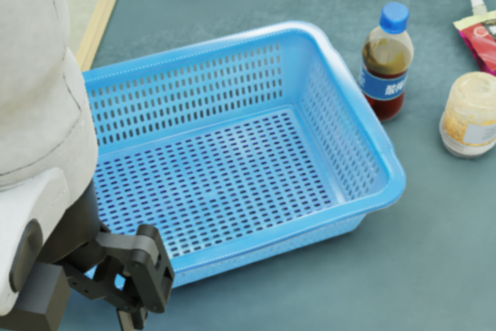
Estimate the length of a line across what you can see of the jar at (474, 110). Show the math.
True size ≈ 8.4 cm
Endpoints: (464, 144), (487, 73)
Size in pixels = sqrt((487 - 464)^2 + (144 - 73)^2) = 75 px
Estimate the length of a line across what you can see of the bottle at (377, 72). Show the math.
True size ≈ 5.3 cm
Endpoints: (360, 69), (405, 78)
Size in pixels = sqrt((405 - 360)^2 + (78 - 69)^2) = 46 px
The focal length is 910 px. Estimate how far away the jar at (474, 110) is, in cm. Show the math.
Distance from the camera = focal length * true size / size in pixels = 910 * 8.4 / 75 = 101.9 cm
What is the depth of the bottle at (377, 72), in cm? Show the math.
Distance from the camera = focal length * true size / size in pixels = 910 * 5.3 / 46 = 104.8 cm
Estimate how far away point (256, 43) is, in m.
1.021
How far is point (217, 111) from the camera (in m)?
1.065
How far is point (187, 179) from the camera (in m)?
1.025
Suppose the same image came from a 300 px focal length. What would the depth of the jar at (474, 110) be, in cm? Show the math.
Distance from the camera = focal length * true size / size in pixels = 300 * 8.4 / 75 = 33.6 cm
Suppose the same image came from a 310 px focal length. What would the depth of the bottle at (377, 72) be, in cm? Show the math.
Distance from the camera = focal length * true size / size in pixels = 310 * 5.3 / 46 = 35.7 cm
